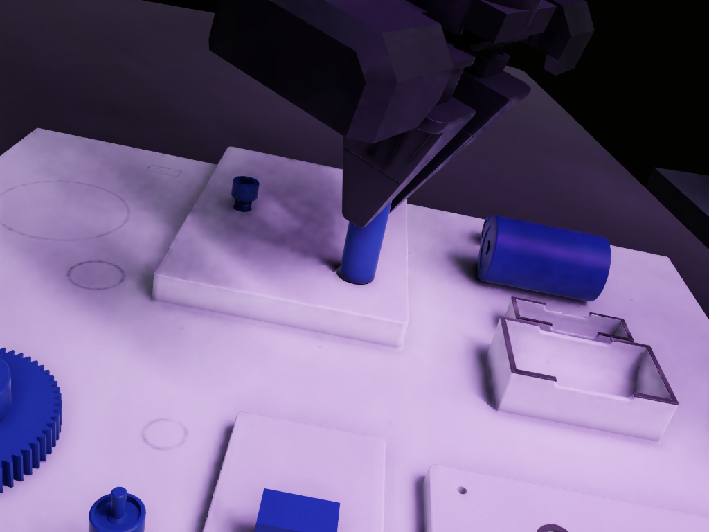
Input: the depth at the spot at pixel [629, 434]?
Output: I'd estimate 29.4 cm.
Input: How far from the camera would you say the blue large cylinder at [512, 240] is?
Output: 36.4 cm, roughly.
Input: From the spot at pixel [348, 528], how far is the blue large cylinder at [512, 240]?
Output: Estimated: 18.7 cm.
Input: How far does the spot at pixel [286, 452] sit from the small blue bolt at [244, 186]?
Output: approx 15.6 cm
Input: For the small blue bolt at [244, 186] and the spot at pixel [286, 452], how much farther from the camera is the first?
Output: Approximately 11.8 cm.
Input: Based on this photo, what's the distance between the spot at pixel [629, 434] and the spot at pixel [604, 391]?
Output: 2.6 cm or so.
